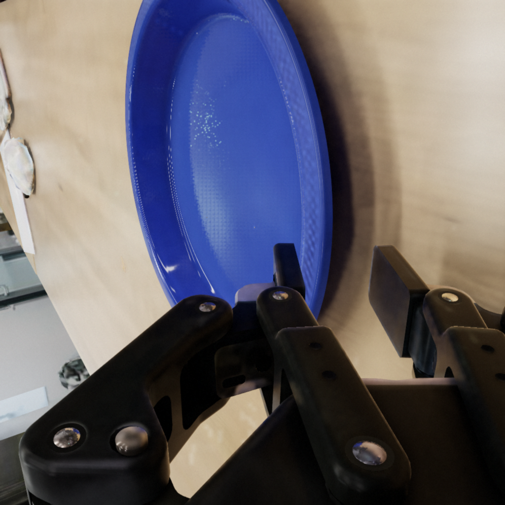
In the gripper's frame, the point at (408,43)'s up/down displacement from the approach line is 72 millimetres up.
In the gripper's frame, the point at (446,26)'s up/down displacement from the approach line is 77 millimetres up.
In the gripper's frame, the point at (383,135)'s up/down displacement from the approach line is 41 millimetres up.
Relative to the end effector, the point at (383,135) falls on the right.
The TCP must translate sideways to align with the point at (446,26), by 32 millimetres right.
